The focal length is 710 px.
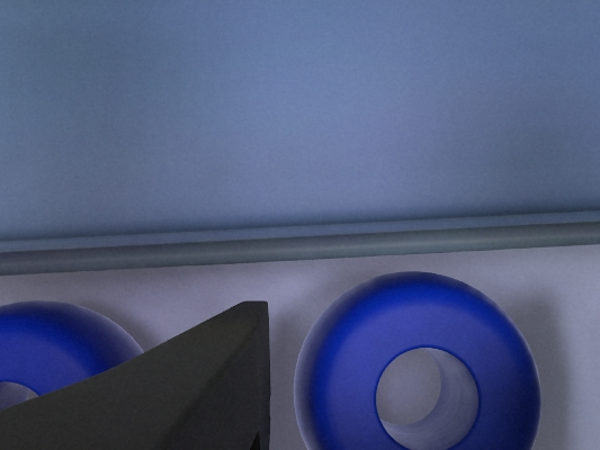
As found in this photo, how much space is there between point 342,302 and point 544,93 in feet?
0.141

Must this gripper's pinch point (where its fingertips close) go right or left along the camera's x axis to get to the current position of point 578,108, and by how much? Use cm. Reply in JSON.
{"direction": "right", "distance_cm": 2.1}

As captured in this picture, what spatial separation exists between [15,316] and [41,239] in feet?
0.061

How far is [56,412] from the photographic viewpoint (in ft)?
0.112

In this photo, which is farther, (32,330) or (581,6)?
(581,6)

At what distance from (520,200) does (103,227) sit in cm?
5.6

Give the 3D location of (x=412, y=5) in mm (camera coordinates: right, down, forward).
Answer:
(16, -31, 100)

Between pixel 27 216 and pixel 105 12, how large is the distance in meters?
0.030

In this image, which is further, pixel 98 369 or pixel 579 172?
pixel 579 172

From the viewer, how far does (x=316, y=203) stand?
96 mm

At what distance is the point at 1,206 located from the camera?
0.315ft

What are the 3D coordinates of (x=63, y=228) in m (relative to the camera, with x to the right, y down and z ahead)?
(-0.031, 0.001, 0.095)

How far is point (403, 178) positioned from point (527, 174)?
1.7cm

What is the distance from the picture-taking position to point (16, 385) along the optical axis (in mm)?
88

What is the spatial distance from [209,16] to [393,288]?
48 millimetres

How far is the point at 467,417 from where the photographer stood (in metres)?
0.078

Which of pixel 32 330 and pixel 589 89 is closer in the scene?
pixel 32 330

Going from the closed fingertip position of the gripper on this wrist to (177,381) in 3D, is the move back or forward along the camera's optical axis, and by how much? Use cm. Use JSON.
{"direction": "back", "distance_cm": 3.8}

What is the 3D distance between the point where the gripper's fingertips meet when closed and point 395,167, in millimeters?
29

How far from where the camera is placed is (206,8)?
10.0 centimetres

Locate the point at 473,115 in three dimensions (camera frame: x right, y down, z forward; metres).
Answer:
(0.024, -0.015, 0.098)

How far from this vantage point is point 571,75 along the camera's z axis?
9.8 cm

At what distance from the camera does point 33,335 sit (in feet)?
0.249

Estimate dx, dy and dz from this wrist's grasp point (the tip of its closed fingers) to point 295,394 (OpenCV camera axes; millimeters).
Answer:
(-18, 5, 4)

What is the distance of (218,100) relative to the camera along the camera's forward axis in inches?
3.86
